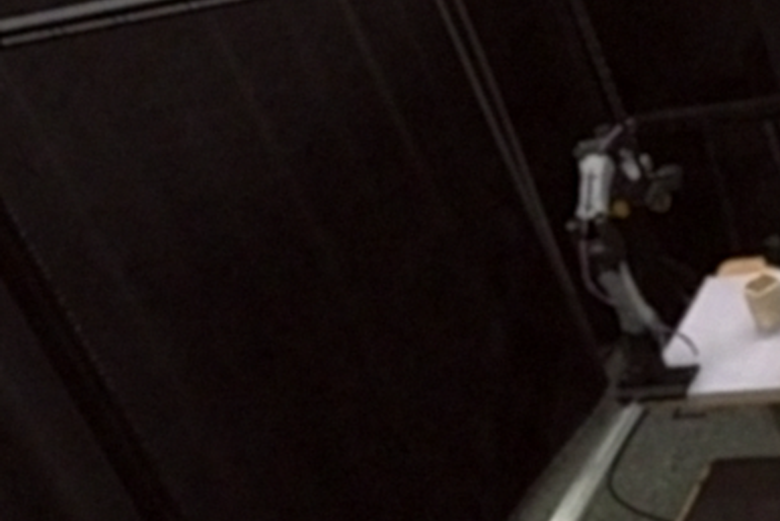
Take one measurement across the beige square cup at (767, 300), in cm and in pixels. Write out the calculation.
Actual span: about 13.7 cm
Endpoints: (757, 273), (777, 327)
Span in the image = sqrt((777 - 757)^2 + (327 - 273)^2) = 58 px
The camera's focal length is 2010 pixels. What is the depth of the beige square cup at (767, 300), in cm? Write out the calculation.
Distance = focal length * actual span / span in the image = 2010 * 13.7 / 58 = 474.8 cm
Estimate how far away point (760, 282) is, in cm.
470.9
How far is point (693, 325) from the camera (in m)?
4.827
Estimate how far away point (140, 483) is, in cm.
408.0
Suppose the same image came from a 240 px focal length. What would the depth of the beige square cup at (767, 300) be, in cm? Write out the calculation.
Distance = focal length * actual span / span in the image = 240 * 13.7 / 58 = 56.7 cm
